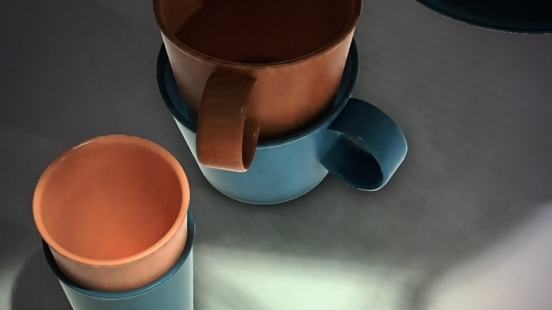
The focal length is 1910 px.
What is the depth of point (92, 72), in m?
0.605
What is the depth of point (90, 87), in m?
0.601
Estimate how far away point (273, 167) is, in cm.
54.8
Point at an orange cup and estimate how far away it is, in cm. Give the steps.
Pixel: (111, 191)
Opposite edges: (111, 134), (111, 292)
Size in pixels = 292 − 134 = 158 px
True size ≈ 4.2 cm
Depth = focal length × true size ÷ size in pixels = 1910 × 4.2 ÷ 158 = 50.8 cm
